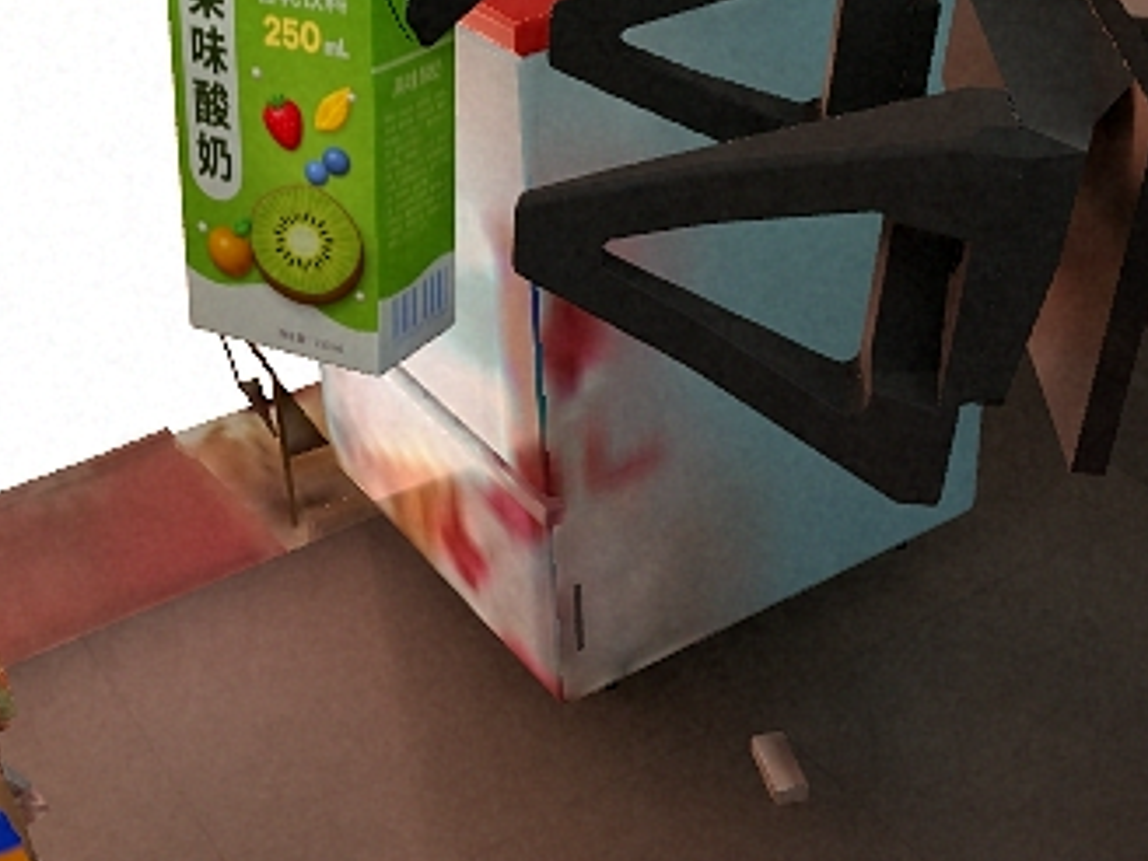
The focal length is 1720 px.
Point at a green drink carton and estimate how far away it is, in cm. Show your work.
Position in the image: (278, 117)
Edge pixels: (178, 145), (455, 145)
Apparent size = 455 - 178 = 277 px
Actual size ≈ 7.2 cm
Distance = focal length * actual size / apparent size = 1720 * 7.2 / 277 = 44.7 cm
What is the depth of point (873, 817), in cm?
183.7
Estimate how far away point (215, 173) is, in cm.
44.7
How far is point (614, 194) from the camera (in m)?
0.28
